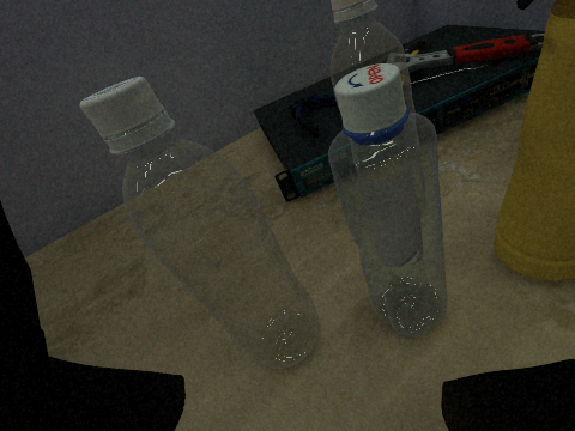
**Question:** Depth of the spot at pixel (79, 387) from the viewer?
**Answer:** I'd estimate 65 millimetres.

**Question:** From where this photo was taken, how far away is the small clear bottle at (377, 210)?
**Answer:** It's about 155 millimetres away.

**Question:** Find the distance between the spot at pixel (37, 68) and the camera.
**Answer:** Around 499 millimetres.

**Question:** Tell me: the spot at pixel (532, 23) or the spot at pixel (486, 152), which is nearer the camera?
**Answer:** That's the spot at pixel (486, 152).

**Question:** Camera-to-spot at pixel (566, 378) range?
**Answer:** It's 53 millimetres away.

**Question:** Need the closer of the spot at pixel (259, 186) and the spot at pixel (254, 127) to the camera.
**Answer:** That's the spot at pixel (259, 186).

